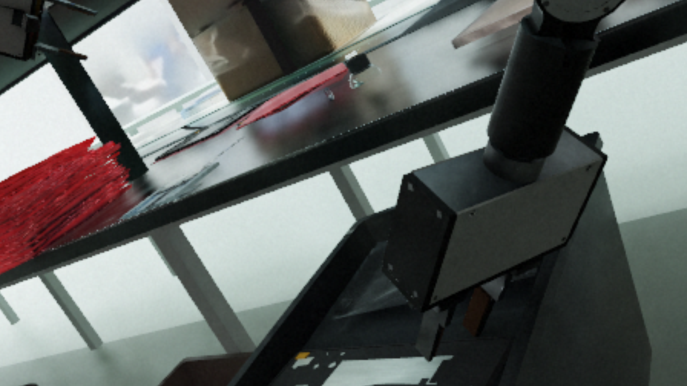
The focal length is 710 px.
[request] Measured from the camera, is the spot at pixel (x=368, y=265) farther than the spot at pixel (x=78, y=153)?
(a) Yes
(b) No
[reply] b
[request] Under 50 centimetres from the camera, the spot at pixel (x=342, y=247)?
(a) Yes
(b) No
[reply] b
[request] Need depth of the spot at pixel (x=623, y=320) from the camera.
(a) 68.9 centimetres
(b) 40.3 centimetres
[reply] a
